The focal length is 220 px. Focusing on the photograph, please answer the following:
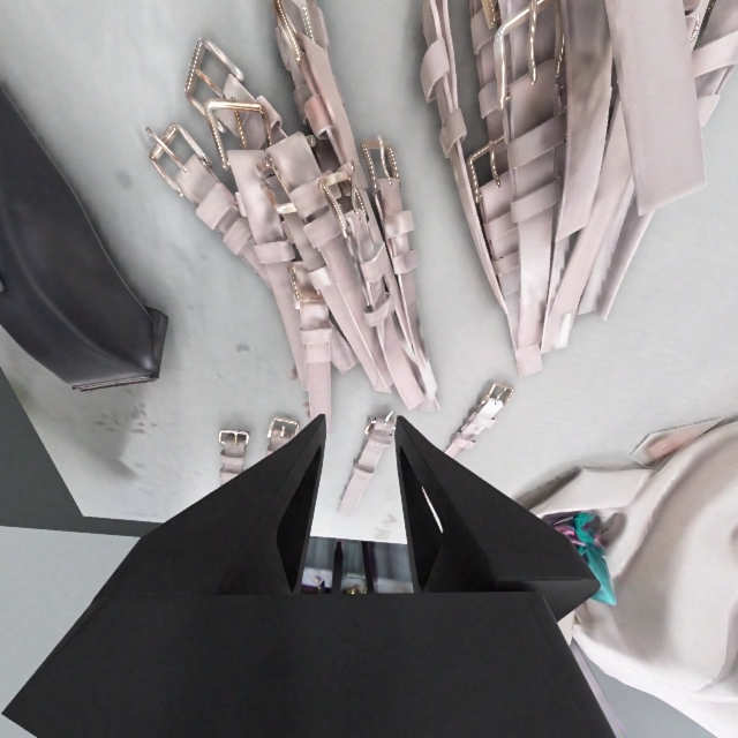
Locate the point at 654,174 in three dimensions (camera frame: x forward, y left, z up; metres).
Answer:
(0.076, -0.098, 0.067)

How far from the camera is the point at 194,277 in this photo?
0.154 meters

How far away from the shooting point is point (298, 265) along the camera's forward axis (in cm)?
13.6

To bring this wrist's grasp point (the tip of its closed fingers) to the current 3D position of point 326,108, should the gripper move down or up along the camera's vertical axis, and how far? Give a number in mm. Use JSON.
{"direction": "up", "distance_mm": 141}

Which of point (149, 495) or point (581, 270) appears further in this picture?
point (149, 495)

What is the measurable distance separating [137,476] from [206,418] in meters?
0.127

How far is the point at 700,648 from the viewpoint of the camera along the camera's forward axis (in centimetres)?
21.1

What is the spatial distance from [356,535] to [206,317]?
0.330 meters

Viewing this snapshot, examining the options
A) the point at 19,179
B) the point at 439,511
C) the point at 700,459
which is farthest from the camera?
the point at 700,459

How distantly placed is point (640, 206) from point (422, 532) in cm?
14.2

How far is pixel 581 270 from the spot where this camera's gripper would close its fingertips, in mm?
162

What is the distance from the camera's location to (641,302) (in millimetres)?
175

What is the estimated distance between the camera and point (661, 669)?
0.224 metres

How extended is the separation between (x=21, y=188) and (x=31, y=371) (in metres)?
0.161

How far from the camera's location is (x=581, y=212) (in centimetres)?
11.4

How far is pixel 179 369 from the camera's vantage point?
0.186m

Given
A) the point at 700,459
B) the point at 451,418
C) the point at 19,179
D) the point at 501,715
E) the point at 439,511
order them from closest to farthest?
the point at 501,715
the point at 439,511
the point at 19,179
the point at 451,418
the point at 700,459

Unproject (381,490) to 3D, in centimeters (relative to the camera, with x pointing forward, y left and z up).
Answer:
(27.1, -1.5, -14.8)

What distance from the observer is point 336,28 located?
106mm

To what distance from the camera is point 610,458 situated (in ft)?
0.852

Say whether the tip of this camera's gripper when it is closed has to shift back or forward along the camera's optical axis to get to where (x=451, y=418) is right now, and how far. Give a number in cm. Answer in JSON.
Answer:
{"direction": "forward", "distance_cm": 10.7}

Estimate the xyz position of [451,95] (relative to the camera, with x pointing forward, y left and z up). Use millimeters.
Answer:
(104, -39, 129)

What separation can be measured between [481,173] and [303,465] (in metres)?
0.184

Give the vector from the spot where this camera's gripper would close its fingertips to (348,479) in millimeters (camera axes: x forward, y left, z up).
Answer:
(143, 19, -100)

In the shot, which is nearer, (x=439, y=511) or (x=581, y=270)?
(x=439, y=511)

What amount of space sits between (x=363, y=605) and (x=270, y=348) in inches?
6.90

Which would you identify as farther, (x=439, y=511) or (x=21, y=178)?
(x=21, y=178)
